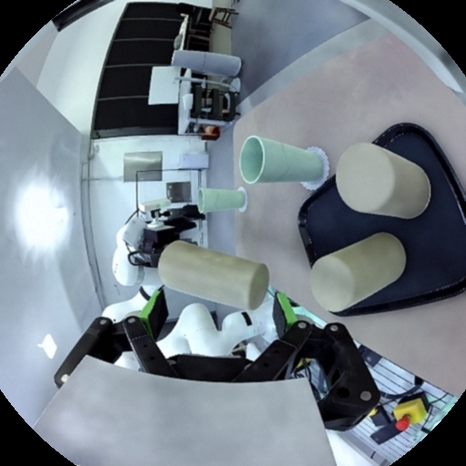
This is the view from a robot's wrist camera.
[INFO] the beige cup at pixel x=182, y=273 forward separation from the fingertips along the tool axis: 4.4 inches
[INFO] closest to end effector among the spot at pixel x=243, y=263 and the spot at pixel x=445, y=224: the spot at pixel x=243, y=263
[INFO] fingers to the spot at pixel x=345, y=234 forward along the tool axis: 7.2 inches
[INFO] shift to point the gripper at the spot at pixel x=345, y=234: right by 9.0 inches / up by 0.5 inches
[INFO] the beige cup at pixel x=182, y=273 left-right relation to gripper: left
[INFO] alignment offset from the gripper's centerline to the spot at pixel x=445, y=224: right by 12.0 inches / up by 2.6 inches
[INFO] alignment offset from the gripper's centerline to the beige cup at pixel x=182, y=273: left by 2.5 inches / down by 1.1 inches
